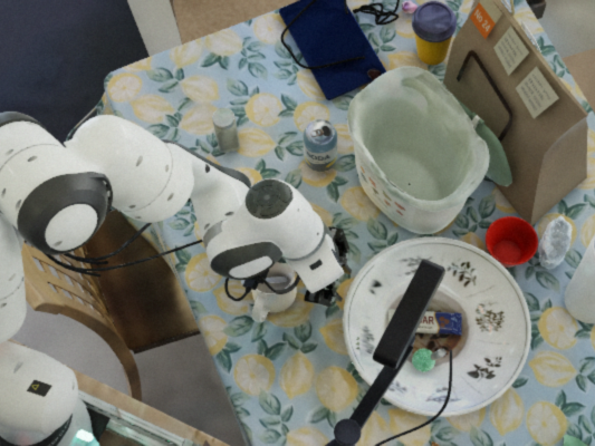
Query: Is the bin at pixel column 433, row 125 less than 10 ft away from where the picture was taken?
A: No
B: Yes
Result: B
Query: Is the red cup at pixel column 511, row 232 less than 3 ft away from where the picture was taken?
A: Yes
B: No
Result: B
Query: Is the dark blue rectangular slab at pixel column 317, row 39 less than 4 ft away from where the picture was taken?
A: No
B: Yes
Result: A
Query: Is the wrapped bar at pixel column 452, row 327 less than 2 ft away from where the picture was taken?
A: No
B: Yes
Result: A
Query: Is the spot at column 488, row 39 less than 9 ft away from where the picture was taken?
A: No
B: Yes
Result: B
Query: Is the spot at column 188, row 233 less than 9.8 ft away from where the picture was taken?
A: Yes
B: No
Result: A
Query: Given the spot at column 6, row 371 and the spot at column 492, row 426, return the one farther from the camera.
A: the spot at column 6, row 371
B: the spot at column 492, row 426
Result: B
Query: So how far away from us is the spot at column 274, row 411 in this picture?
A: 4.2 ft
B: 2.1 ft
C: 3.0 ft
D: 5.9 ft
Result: D
